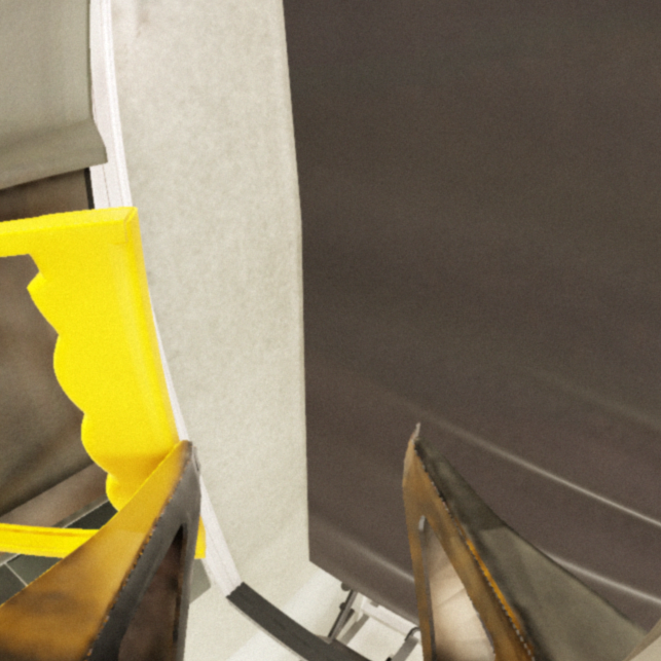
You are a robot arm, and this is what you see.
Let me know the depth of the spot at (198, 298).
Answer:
It's about 551 millimeters away.
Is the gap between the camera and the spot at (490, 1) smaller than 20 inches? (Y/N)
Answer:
Y
